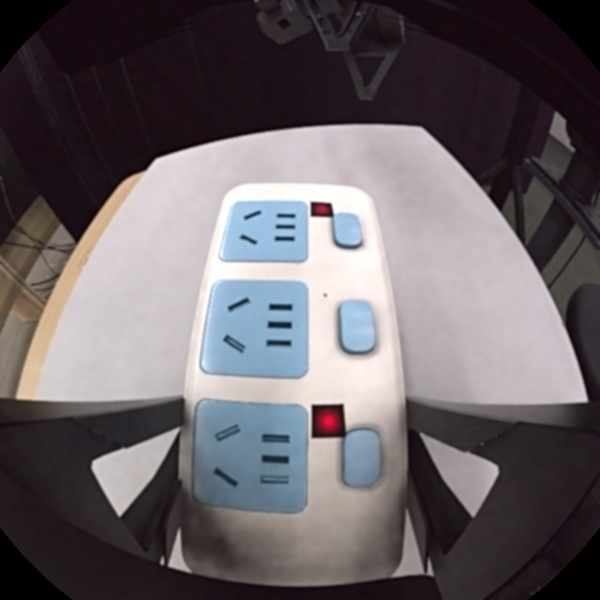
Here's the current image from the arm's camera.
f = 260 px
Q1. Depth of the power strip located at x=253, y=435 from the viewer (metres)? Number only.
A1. 0.067

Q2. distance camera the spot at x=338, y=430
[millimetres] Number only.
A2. 69

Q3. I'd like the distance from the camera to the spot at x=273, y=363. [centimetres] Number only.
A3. 7.7

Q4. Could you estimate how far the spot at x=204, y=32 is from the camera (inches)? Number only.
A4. 22.6

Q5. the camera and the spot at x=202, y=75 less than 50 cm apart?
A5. no

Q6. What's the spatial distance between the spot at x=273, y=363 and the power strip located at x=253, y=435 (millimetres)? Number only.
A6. 23

